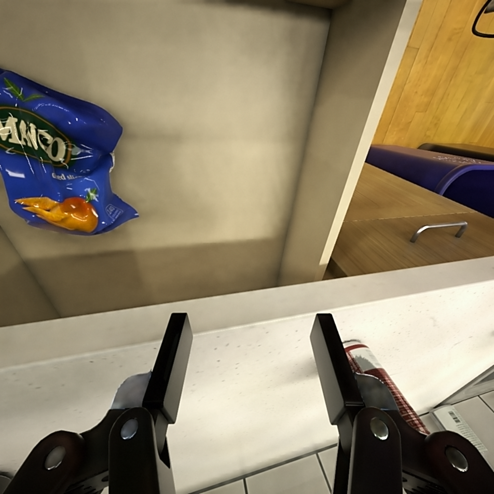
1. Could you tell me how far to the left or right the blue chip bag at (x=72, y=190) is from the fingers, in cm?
left by 14.5 cm
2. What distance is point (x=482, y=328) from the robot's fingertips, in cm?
about 44.3 cm
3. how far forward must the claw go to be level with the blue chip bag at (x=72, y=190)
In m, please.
about 0.104 m
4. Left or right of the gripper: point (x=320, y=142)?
right
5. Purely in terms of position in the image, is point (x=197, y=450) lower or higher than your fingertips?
lower
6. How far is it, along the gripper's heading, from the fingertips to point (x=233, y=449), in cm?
about 3.2 cm
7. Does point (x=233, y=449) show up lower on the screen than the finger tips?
yes
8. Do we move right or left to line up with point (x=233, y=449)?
left
